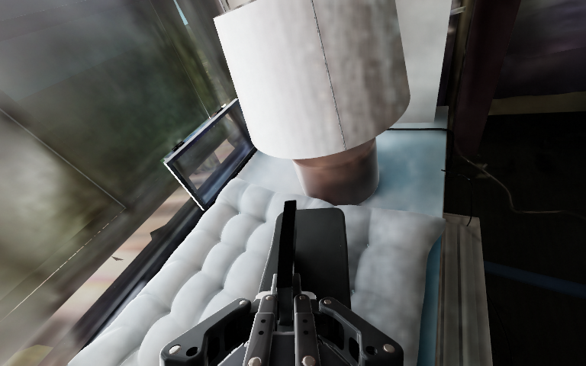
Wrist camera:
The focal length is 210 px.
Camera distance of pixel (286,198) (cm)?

Maybe 39.5 centimeters.

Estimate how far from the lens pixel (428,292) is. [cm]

I'd estimate 27.6 centimeters.

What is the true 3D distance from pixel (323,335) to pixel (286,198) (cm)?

Estimated: 26.0 centimeters.

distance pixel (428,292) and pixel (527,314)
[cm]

Roughly 95.8 centimeters.

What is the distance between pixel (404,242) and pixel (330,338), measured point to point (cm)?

~18.6 centimeters

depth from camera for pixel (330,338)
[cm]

Around 14.9 centimeters.

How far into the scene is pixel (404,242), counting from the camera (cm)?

28.6 centimeters or so.

